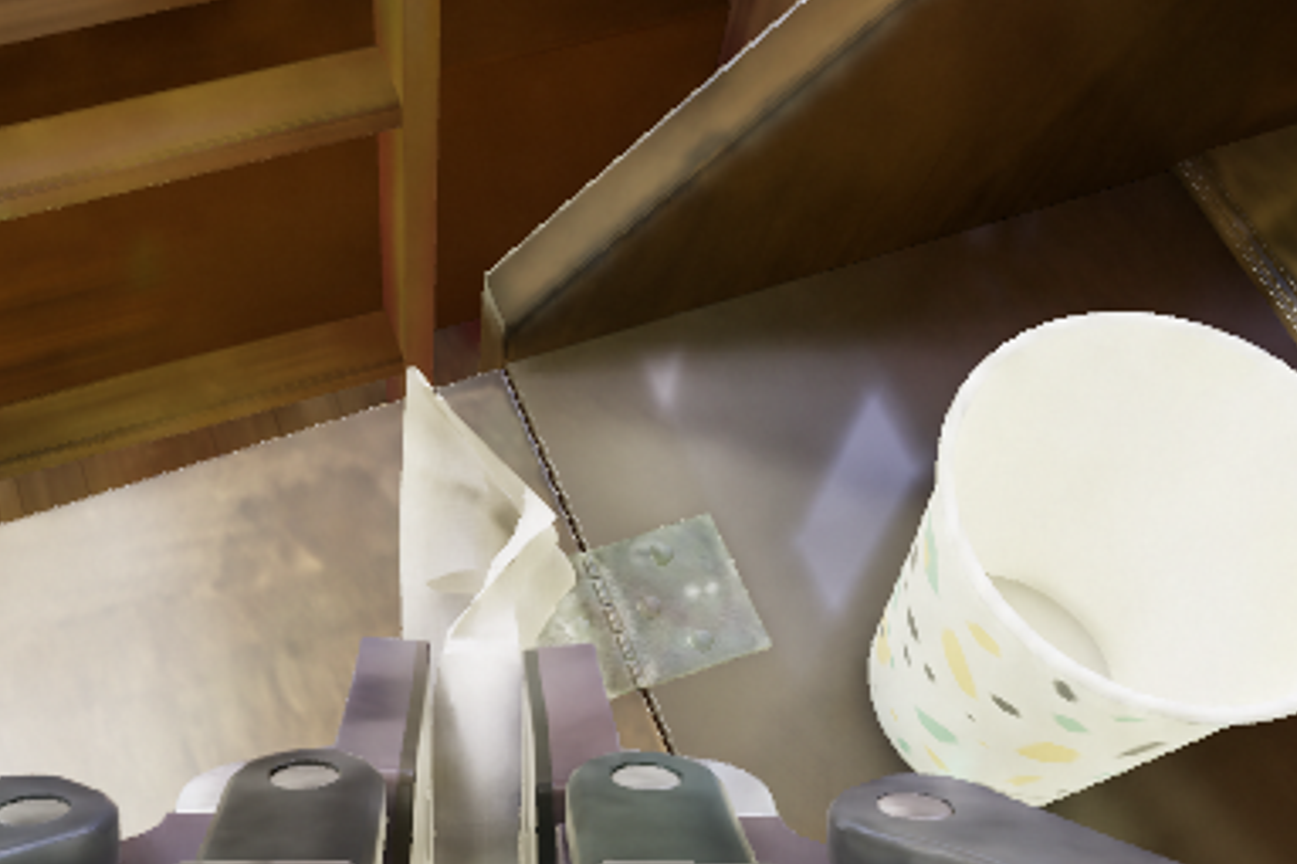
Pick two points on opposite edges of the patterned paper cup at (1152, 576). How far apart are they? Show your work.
Real span ≈ 9.9 cm
Edge pixels: (1085, 785), (1230, 335)
Span in the image = sqrt((1230 - 1085)^2 + (785 - 335)^2) = 473 px
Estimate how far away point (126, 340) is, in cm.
126.8
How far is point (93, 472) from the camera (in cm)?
132.9
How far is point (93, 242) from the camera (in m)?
1.150
